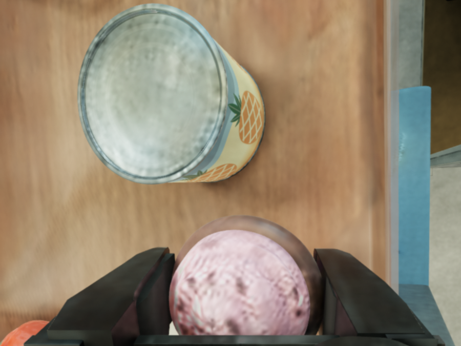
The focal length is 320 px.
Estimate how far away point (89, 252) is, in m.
0.202
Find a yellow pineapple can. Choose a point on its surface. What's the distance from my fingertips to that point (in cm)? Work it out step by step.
Where the fingertips would meet: at (245, 276), depth ≈ 11.4 cm
Yellow pineapple can: at (153, 115), depth ≈ 12.1 cm
Ahead = object depth - fingertip depth = 12.1 - 11.4 = 0.7 cm
Right of the fingertips ≈ -3.6 cm
Down from the fingertips ≈ -6.0 cm
Straight-line distance = √(ahead² + right² + down²) = √(0.7² + (-3.6)² + (-6.0)²) = 7.0 cm
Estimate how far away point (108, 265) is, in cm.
19.9
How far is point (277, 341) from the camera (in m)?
0.075
